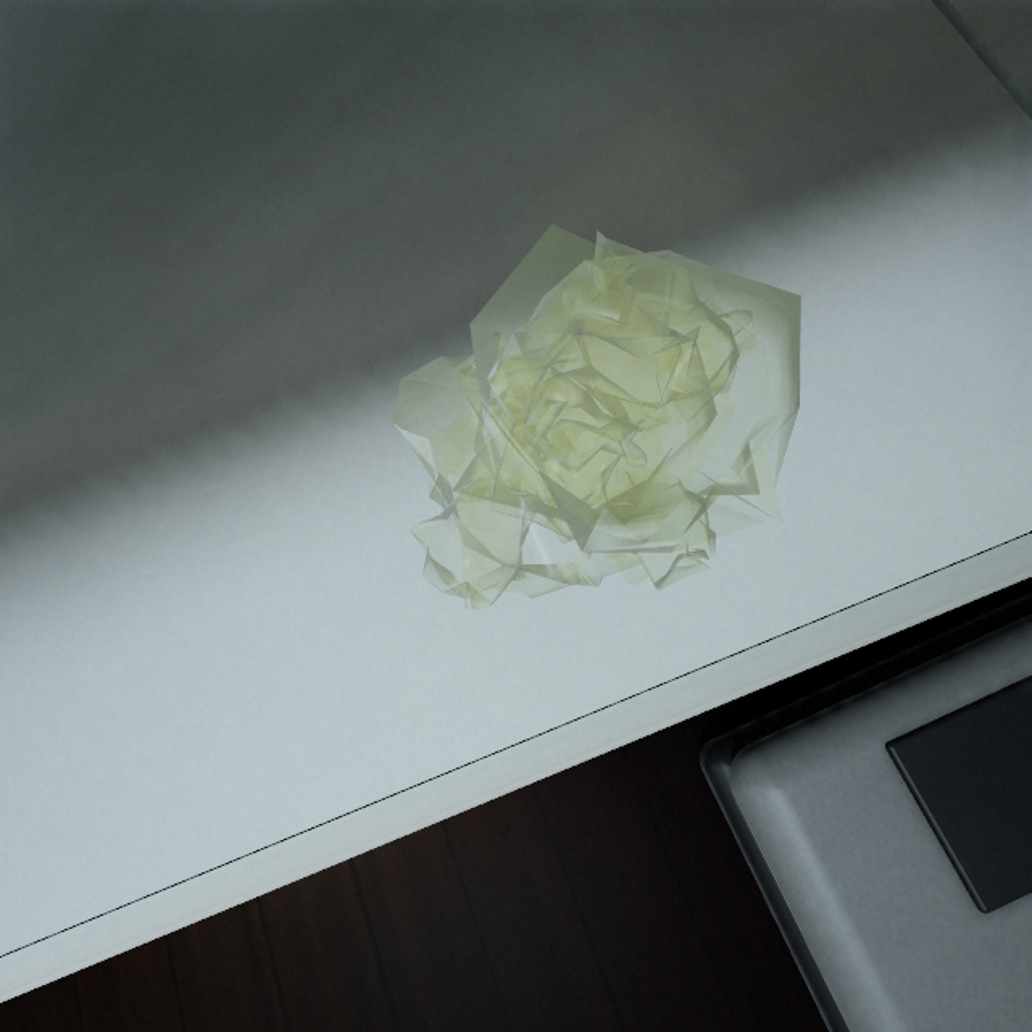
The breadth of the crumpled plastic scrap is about 10.5 cm.
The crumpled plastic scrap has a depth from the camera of 13.7 cm.
